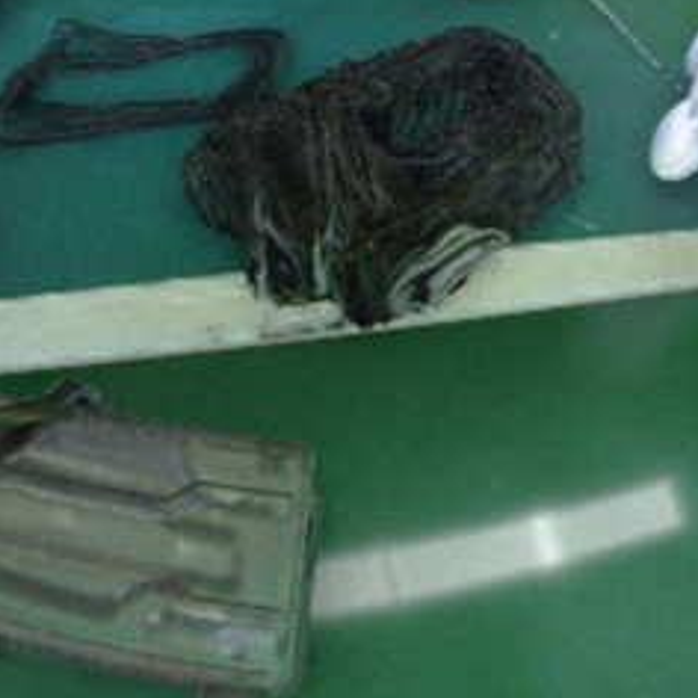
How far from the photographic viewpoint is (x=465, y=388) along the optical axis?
33.6cm

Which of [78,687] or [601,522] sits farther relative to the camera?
[601,522]

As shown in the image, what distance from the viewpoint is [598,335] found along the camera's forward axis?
0.36 m

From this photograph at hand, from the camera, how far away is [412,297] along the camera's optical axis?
1.124 ft

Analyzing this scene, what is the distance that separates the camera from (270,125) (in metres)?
0.33

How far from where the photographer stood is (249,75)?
0.42 m

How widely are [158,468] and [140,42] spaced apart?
345 mm

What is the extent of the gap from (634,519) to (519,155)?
8.13 inches

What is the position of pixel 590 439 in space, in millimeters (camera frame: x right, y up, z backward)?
(124, -48, -329)

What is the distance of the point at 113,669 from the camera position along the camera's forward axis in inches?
9.83

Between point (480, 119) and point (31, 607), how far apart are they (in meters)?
0.33

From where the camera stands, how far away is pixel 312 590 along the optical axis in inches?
10.84

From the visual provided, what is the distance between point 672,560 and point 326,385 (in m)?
0.20

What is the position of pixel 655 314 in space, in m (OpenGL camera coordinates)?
(0.183, 0.018, -0.370)

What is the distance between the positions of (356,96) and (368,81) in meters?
0.03

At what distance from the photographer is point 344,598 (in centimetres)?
28.2

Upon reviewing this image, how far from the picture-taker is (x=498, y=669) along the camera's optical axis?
0.892 ft

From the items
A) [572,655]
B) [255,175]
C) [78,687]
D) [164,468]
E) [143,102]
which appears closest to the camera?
[164,468]

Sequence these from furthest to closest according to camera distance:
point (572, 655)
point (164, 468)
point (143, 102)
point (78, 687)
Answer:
point (143, 102)
point (572, 655)
point (78, 687)
point (164, 468)

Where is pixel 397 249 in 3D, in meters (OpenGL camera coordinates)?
(0.024, 0.049, -0.326)

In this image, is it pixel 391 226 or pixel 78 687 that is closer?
pixel 78 687

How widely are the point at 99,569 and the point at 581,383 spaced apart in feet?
0.84

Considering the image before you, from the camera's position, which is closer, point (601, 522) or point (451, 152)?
point (601, 522)
